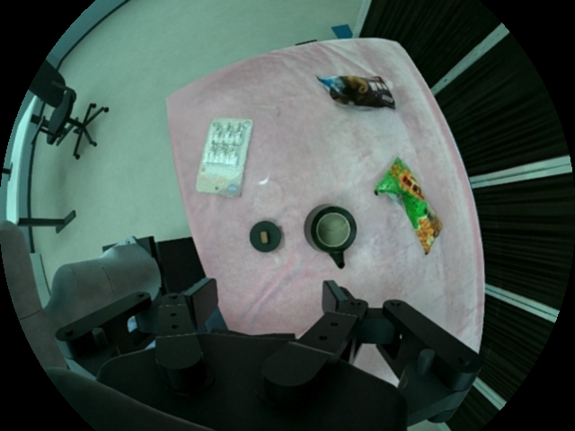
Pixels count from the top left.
At what distance from the camera does the black teapot near <327, 219> appear? Round it. Looks like 15 inches.
does the dark brown snack bag near <340, 85> sit further than 30 inches away from the lens No
Would the spot at <163, 281> be farther from the viewpoint than the spot at <328, 309>? Yes
Need depth of the dark lid near <262, 238> from the camera. Round it. Maybe 14 inches.
Less than 24 inches between the lens and the spot at <327, 250>? Yes
Which is at a greater distance from the camera, the spot at <82, 307> or the spot at <357, 96>? The spot at <357, 96>, it's more distant.
